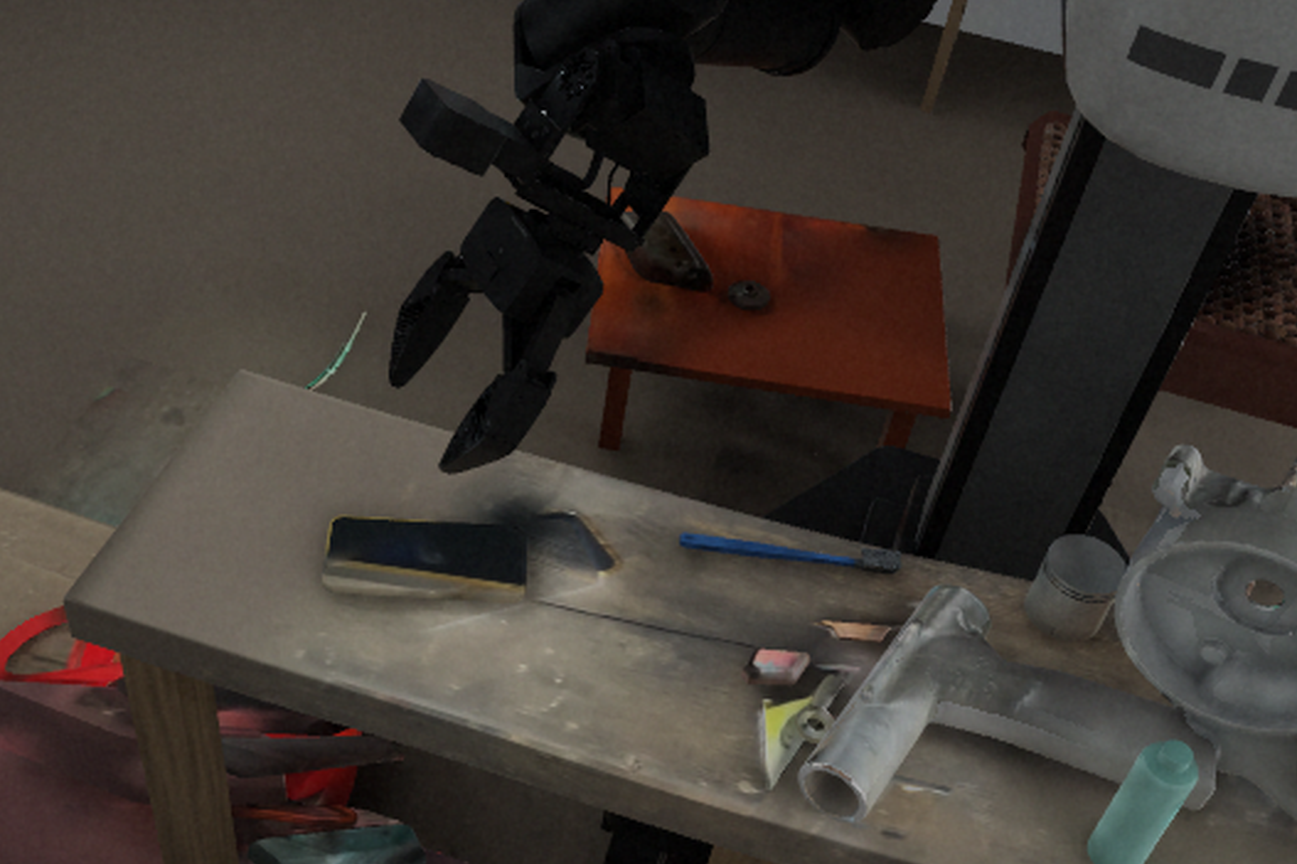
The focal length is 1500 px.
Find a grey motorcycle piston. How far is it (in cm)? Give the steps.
Pixel: (1066, 577)
Edges: (1052, 637), (1098, 539)
Apparent size = sqrt((1098 - 1052)^2 + (637 - 539)^2) = 108 px
True size: about 8.1 cm
Distance from the camera = focal length * true size / apparent size = 1500 * 8.1 / 108 = 112.5 cm
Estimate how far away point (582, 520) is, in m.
1.179
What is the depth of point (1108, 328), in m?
1.284
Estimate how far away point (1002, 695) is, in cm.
102.8
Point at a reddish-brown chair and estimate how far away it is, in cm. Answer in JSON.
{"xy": [1253, 368], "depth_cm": 186.3}
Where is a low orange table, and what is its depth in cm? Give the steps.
Pixel: (855, 331)
Edges: (590, 324), (944, 321)
Apparent size = sqrt((944 - 590)^2 + (324 - 321)^2) = 354 px
True size: about 51.0 cm
Distance from the camera = focal length * true size / apparent size = 1500 * 51.0 / 354 = 216.1 cm
